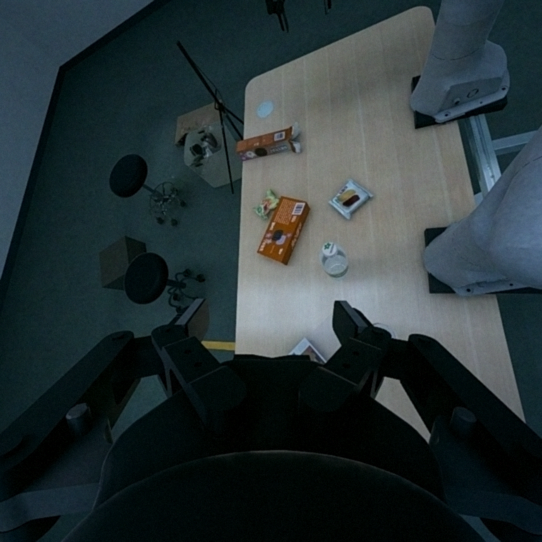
### How would the gripper need to translate, in its own coordinates, for its tips to touch the spot at <536, 226>? (in cm)
right by 26.5, up by 5.2 and forward by 7.8

### How would the gripper need to translate, in its own coordinates, for its tips to touch the spot at <489, 223>? (in cm)
right by 34.5, up by 4.9 and forward by 20.8

### How would the gripper need to translate, in its own coordinates, for its tips to touch the spot at <536, 197>? (in cm)
right by 27.4, up by 8.1 and forward by 9.3

### how far sideways is the clear water bottle seen at <336, 273> from the tool tip
(in cm)
right by 16.5

### How far is the clear water bottle seen at <336, 273> beyond where the jaws currently end, along the gripper axis? (in cm)
37.7

